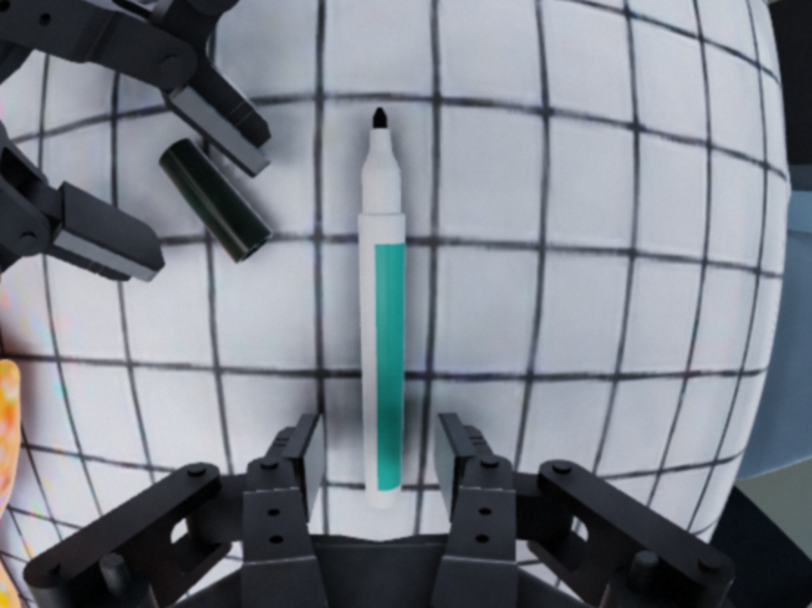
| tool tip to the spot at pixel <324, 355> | 3.6 centimeters |
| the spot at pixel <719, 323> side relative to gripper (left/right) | right |
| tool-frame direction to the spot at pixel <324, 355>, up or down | up |
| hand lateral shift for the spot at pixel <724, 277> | right by 14.4 centimeters |
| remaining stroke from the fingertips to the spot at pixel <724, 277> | 0.7 centimeters |
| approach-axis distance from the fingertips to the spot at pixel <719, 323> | 0.9 centimeters |
